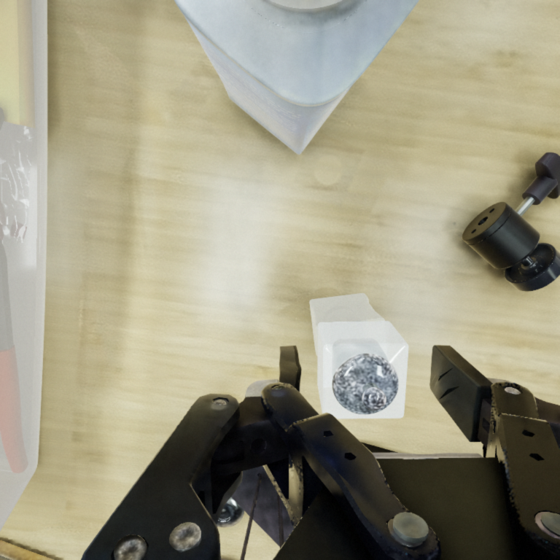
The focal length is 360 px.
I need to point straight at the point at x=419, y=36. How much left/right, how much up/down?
right: 0.037 m, up: 0.156 m
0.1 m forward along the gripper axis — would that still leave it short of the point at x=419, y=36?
no
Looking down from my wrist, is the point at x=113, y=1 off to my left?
yes
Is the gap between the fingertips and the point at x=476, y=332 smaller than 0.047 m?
no
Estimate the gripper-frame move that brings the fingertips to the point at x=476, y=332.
right: 0.090 m, down: 0.015 m, forward: 0.071 m
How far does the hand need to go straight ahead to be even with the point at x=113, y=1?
0.070 m
